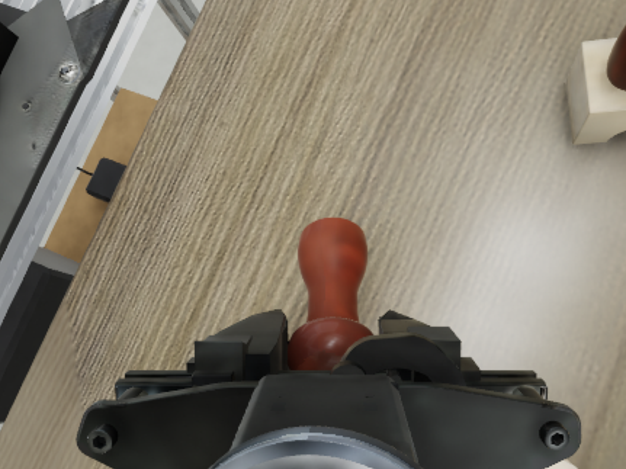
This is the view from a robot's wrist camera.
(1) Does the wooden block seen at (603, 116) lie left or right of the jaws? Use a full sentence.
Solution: To bring the tool in line with the wooden block seen at (603, 116), nudge it right.
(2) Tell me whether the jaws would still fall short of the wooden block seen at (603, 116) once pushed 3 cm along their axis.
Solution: yes
